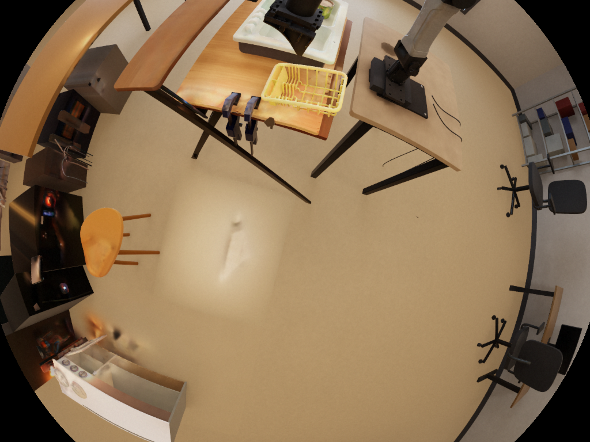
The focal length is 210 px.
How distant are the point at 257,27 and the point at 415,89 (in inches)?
21.56

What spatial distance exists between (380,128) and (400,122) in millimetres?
74

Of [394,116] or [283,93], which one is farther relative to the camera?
[394,116]

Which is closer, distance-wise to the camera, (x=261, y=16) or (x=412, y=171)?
(x=261, y=16)

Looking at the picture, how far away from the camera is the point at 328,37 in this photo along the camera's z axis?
447 mm

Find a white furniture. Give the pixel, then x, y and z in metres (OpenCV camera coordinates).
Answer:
(146, 399), at (-1.011, 1.210, 0.840)

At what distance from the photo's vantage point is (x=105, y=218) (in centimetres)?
62.9

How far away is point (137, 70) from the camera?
316mm

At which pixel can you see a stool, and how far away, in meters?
(108, 236), 0.628 meters

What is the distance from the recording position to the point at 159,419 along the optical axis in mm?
608

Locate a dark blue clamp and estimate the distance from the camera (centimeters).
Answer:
(253, 130), 50.9 centimeters

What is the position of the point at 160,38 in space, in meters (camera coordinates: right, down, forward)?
(-0.343, -0.467, 0.327)

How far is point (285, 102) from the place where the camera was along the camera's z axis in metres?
0.42

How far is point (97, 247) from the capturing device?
614 millimetres

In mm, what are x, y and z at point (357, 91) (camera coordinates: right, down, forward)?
(183, -381, 532)

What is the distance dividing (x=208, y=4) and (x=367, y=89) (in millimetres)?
551

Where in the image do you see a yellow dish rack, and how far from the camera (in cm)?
[276, 82], 42.7 cm

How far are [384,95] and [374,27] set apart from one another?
1.431 ft

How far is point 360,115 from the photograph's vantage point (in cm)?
52.7

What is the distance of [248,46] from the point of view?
424 mm

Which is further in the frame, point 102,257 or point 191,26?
point 102,257
